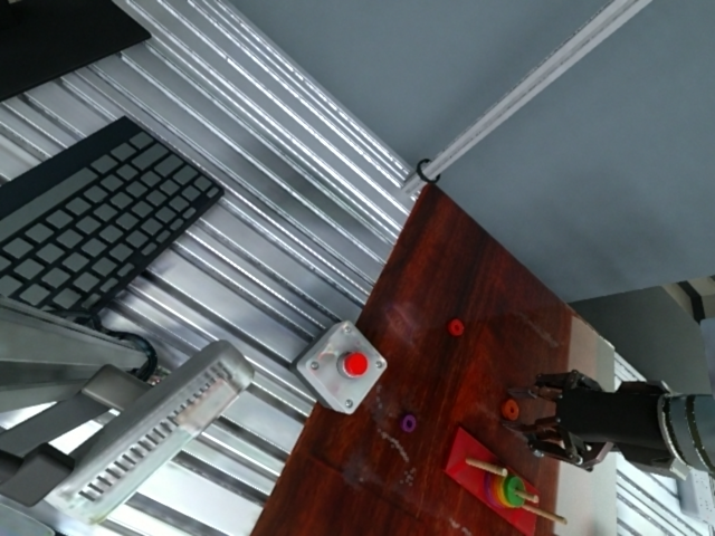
Can you tell how far point (49, 523) is from the camera?
[A] 40.1 centimeters
[B] 22.8 centimeters
Answer: B
Length of the straight line joining point (463, 105) and point (325, 132)?
[A] 22.1 centimeters
[B] 10.5 centimeters
[C] 7.2 centimeters
[D] 15.2 centimeters
Answer: A
Distance of point (325, 132) from the lens?
[A] 48.2 centimeters
[B] 25.4 centimeters
Answer: A
distance from camera to the green block at (509, 488)?
[A] 38.2 centimeters
[B] 22.4 centimeters
Answer: A
Point (47, 155) — depth?
[A] 48.2 centimeters
[B] 11.7 centimeters
[C] 30.1 centimeters
[D] 18.8 centimeters
Answer: C
Next: point (463, 105) or point (98, 260), which is closer to the camera?
[A] point (98, 260)
[B] point (463, 105)
Answer: A
what is distance of point (540, 265) to the camera
[A] 44.2 centimeters
[B] 62.4 centimeters
[C] 87.9 centimeters
[D] 31.4 centimeters
Answer: B
